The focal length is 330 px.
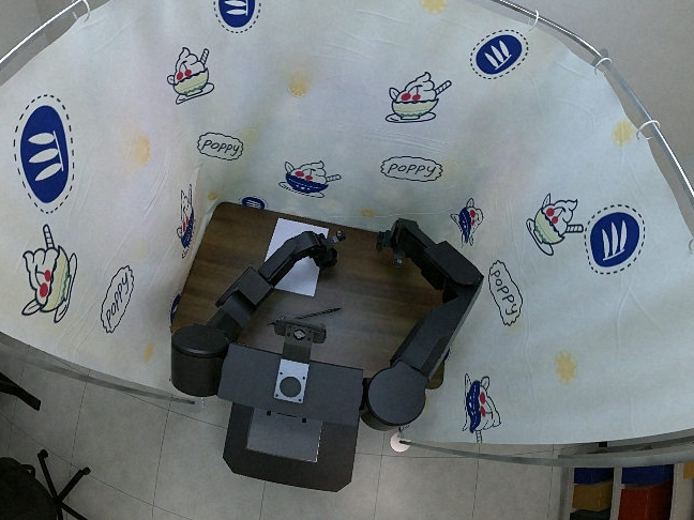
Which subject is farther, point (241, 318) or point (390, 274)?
point (390, 274)

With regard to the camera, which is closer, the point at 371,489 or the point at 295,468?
the point at 295,468

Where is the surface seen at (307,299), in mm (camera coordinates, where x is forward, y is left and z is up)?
(1174, 141, -141)

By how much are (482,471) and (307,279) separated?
5.146ft

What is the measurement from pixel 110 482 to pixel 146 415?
518 millimetres

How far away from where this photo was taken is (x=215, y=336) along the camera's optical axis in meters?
0.631

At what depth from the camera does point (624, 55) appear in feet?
3.153

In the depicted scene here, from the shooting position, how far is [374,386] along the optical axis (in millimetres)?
592

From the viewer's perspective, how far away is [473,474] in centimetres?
156.1

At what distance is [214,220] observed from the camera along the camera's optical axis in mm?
1262

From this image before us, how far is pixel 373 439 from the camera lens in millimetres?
1622

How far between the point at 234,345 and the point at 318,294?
2.009 ft

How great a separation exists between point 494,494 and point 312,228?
1.874 metres

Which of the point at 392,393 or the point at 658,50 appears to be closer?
the point at 392,393

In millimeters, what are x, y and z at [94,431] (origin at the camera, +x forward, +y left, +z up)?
(1355, 1497, -1024)

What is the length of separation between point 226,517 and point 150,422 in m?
0.662

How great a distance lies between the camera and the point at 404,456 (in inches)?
62.65

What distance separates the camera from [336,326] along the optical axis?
1142mm

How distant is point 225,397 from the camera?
1.768ft

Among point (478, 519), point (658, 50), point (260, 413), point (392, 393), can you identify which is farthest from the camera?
point (478, 519)

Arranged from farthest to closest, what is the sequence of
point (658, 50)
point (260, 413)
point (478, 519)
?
point (478, 519), point (658, 50), point (260, 413)

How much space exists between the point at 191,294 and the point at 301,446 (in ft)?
2.405

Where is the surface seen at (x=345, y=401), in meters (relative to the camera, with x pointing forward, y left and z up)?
(0.568, 0.006, -0.261)
